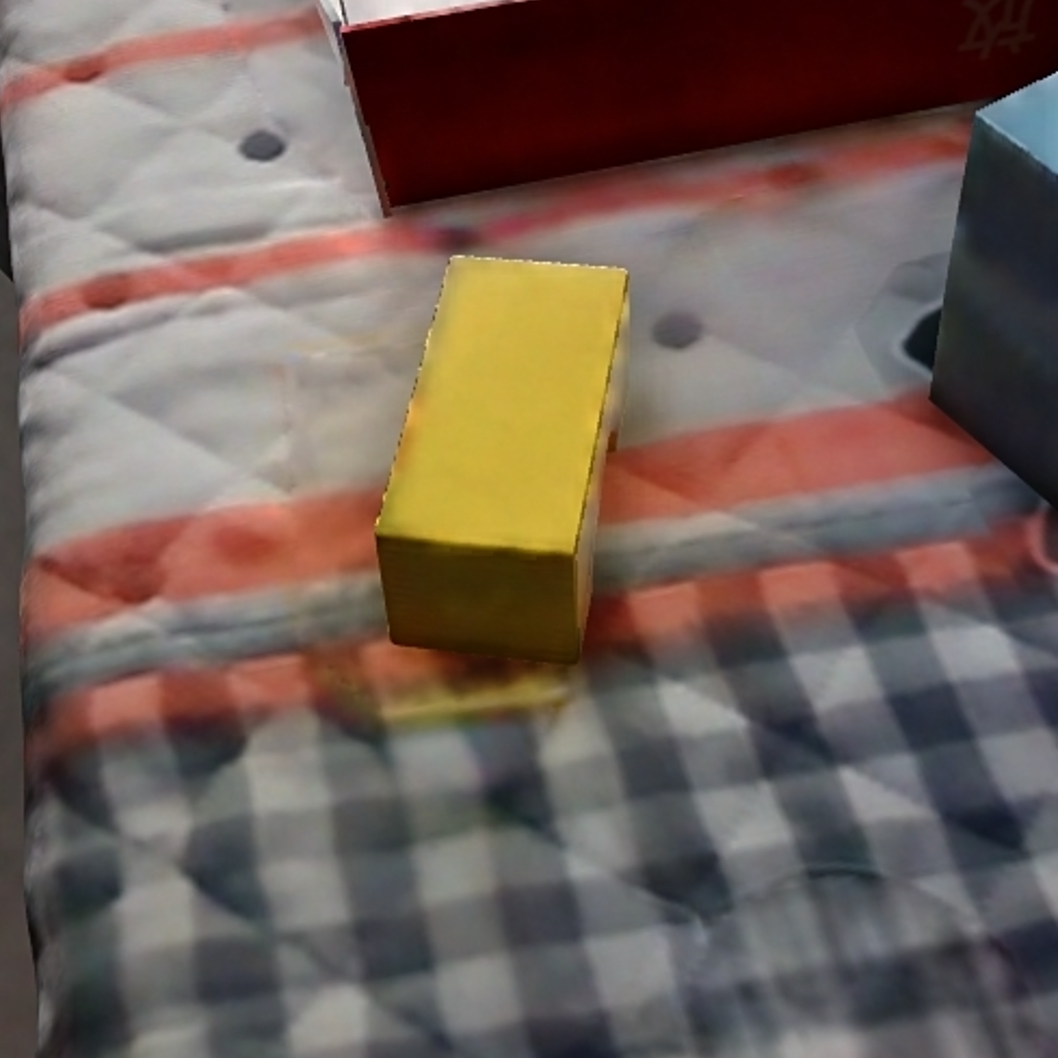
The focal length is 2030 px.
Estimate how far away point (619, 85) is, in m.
0.36
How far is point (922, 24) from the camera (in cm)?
36.4
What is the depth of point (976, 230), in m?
0.30
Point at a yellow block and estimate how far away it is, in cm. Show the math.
Pixel: (554, 377)
Opposite edges: (466, 653), (537, 261)
Size in pixels = √((537 - 466)² + (653 - 261)²) = 398 px
Actual size ≈ 6.4 cm
Depth = focal length · actual size / size in pixels = 2030 · 6.4 / 398 = 32.6 cm
